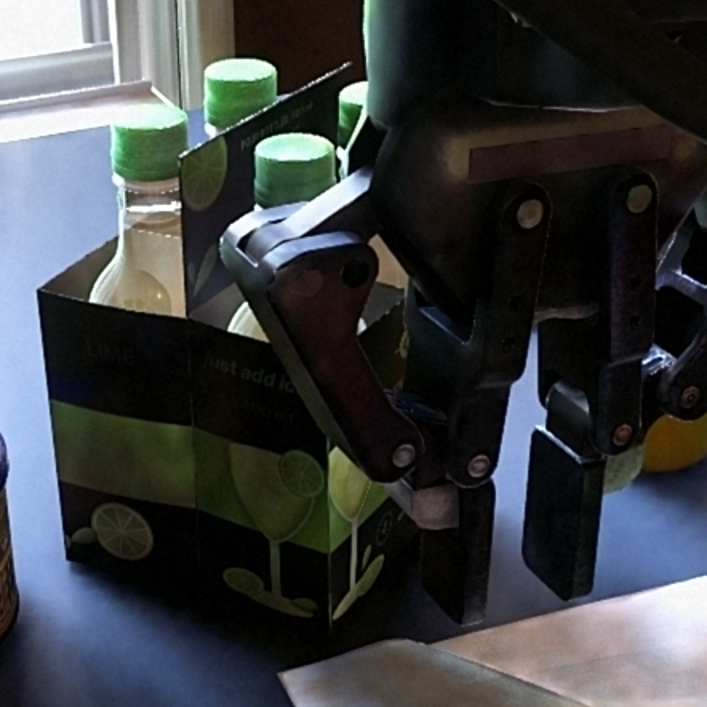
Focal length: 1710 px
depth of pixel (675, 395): 0.381 meters
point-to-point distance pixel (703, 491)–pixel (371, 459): 0.344 meters
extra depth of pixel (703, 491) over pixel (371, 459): 0.316 meters
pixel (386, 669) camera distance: 0.558 meters
